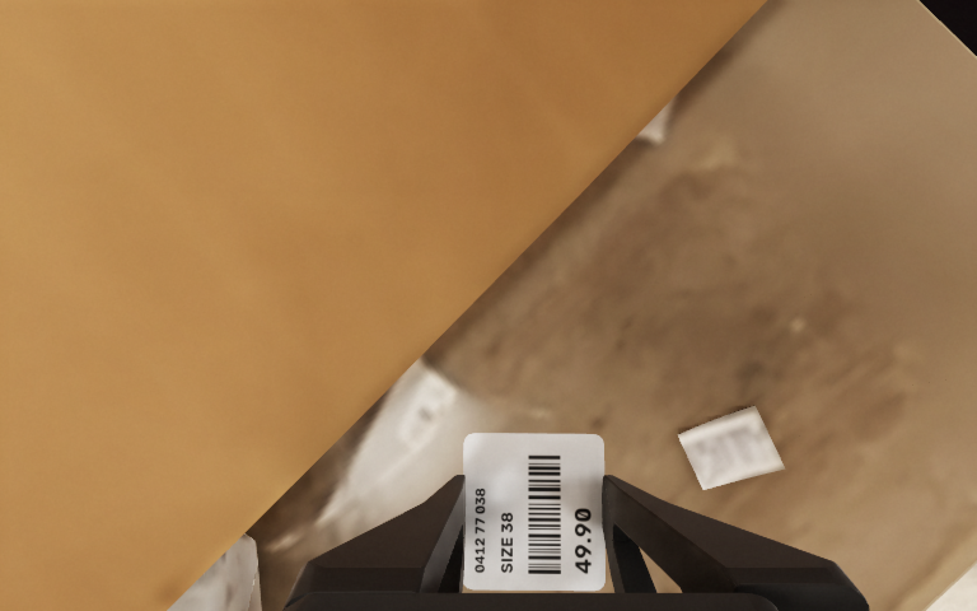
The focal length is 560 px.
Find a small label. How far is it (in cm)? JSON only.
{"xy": [721, 446], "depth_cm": 27.3}
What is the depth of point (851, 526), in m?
0.272
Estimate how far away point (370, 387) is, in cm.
15.7
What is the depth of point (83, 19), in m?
0.132
